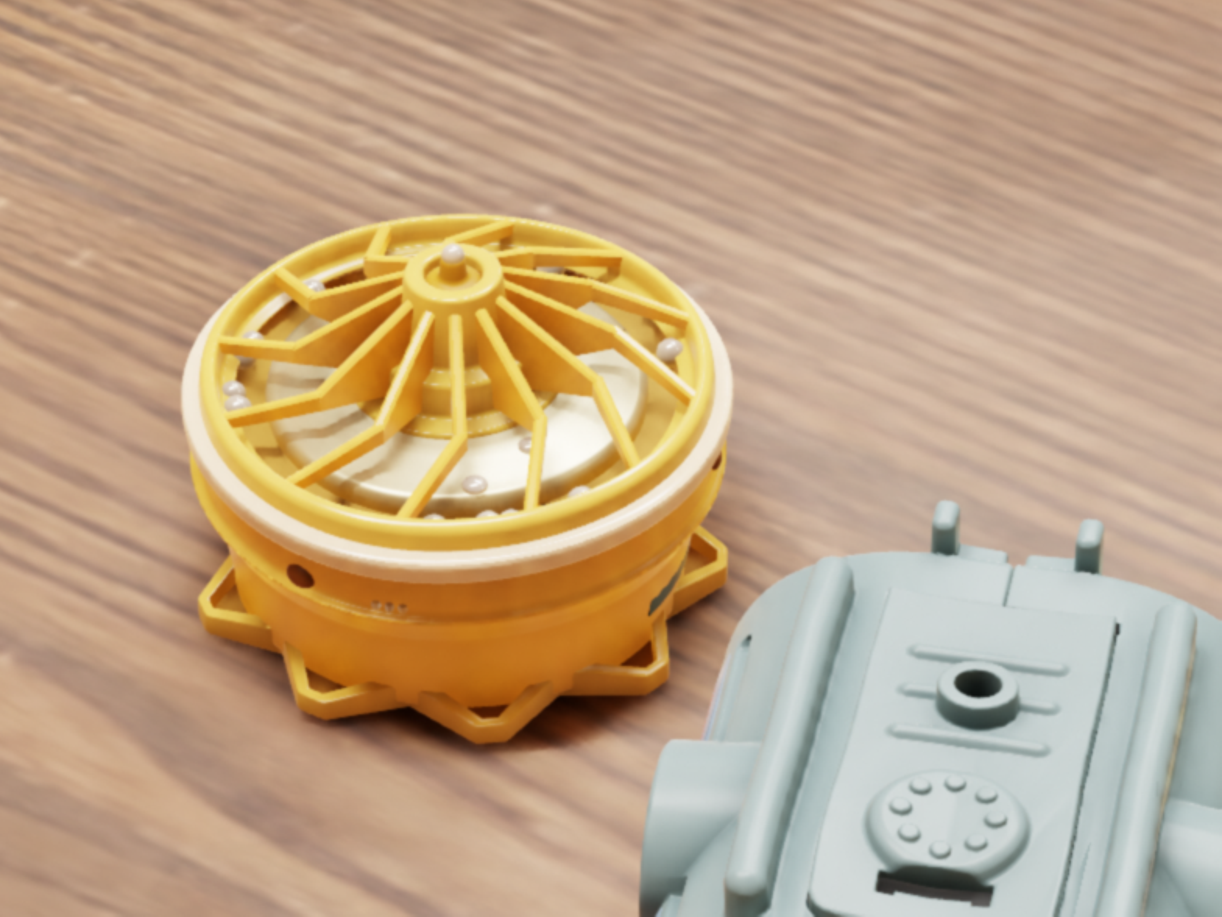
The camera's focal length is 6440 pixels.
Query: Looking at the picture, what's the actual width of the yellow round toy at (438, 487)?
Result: ~4.9 centimetres.
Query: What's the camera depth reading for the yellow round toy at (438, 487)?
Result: ~58.5 centimetres.
